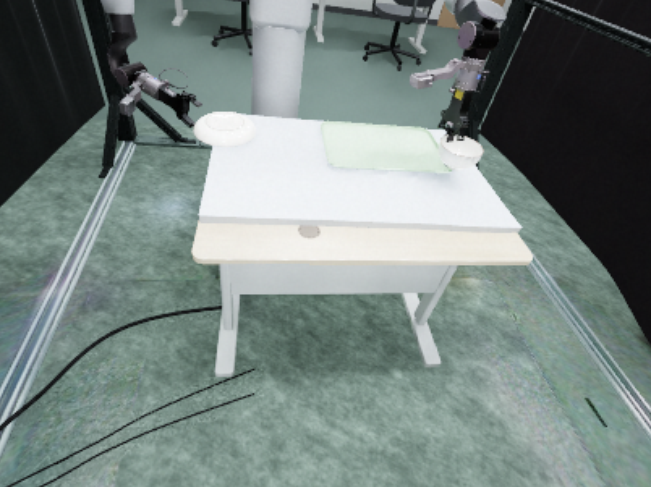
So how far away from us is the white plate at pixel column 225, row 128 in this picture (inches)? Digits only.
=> 39.7
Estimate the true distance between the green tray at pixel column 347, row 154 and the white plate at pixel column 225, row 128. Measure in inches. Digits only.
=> 13.9
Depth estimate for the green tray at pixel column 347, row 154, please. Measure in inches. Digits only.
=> 41.4
